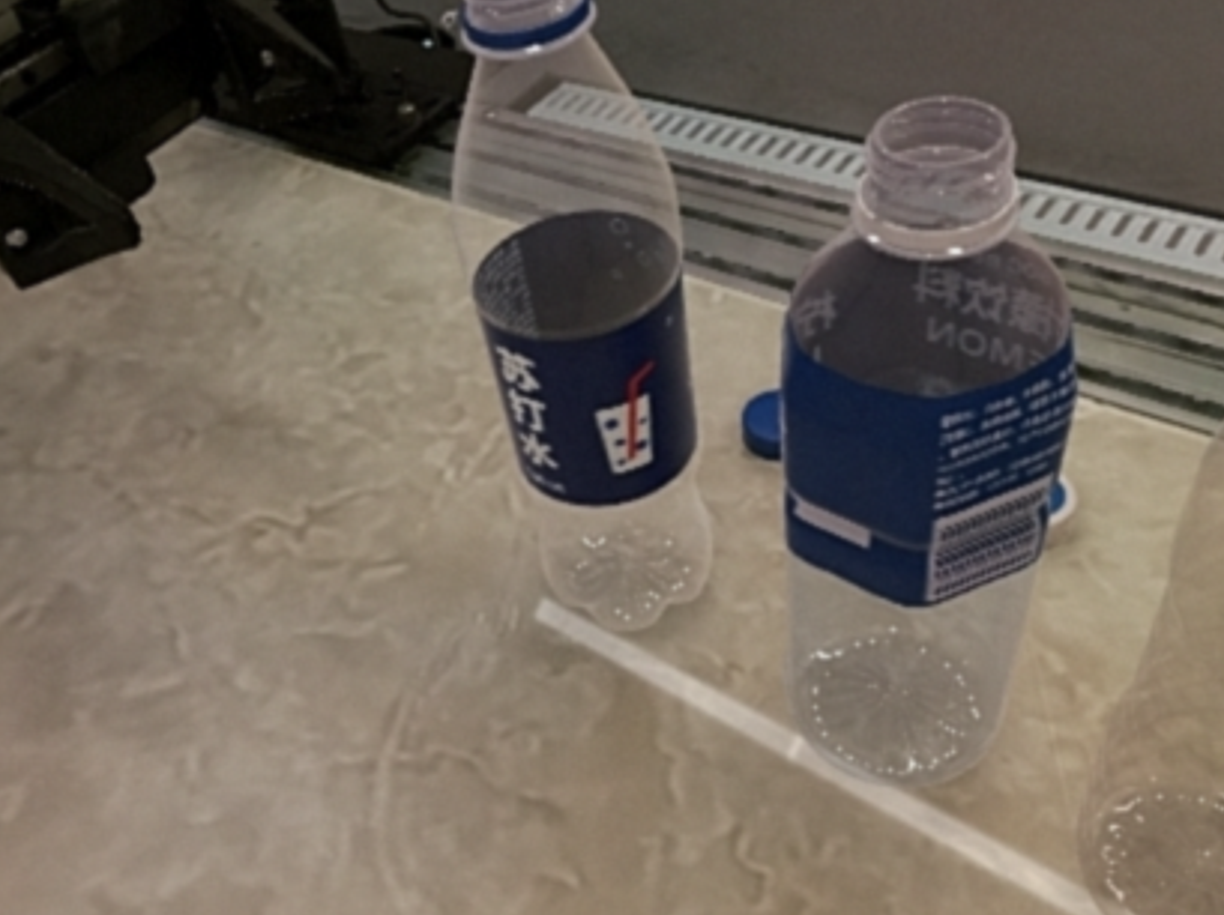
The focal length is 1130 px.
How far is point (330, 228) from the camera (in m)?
0.622
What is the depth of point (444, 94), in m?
0.680
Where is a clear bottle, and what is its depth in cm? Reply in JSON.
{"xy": [623, 497], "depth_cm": 34.3}
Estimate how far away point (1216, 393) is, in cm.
42.2
